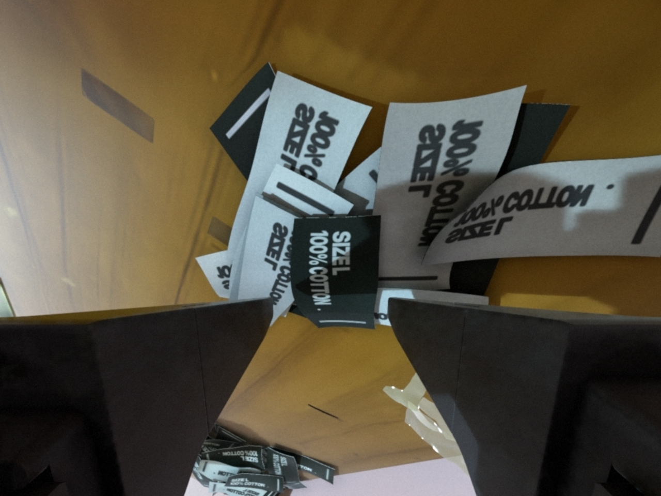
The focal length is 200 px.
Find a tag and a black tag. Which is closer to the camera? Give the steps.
Tag: pixel (247, 478), depth ≈ 31.5 cm
Black tag: pixel (337, 254), depth ≈ 10.0 cm
Comparison: 10.0 < 31.5
Answer: black tag
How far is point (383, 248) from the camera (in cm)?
10.2
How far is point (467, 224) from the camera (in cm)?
9.0
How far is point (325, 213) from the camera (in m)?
0.097
